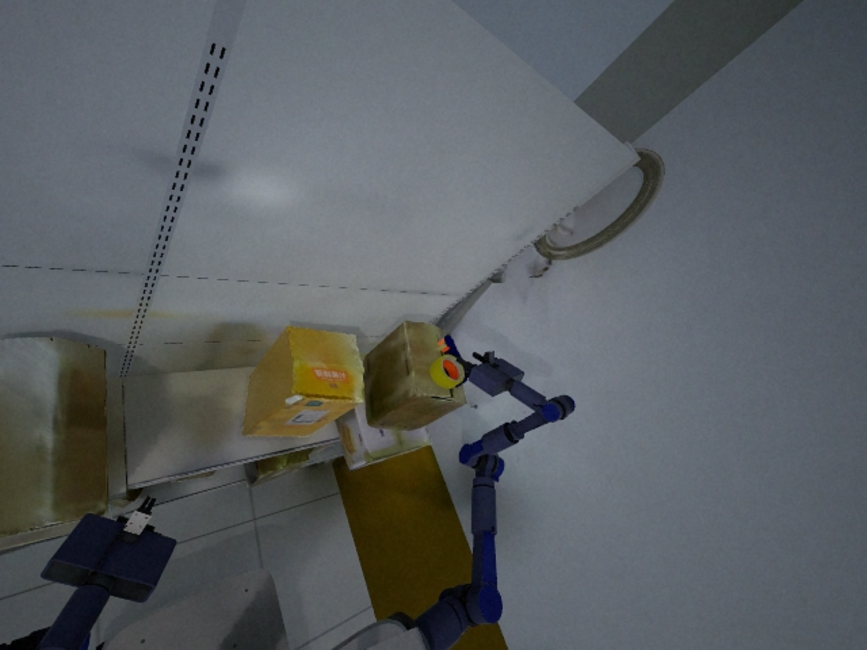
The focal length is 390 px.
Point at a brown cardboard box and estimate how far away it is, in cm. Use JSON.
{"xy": [401, 359], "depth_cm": 121.1}
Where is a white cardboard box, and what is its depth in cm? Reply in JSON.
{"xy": [390, 444], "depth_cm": 131.5}
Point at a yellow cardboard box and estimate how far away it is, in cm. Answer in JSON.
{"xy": [310, 389], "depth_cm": 100.1}
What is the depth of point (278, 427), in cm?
115.9
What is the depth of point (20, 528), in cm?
64.0
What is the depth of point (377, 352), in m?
1.33
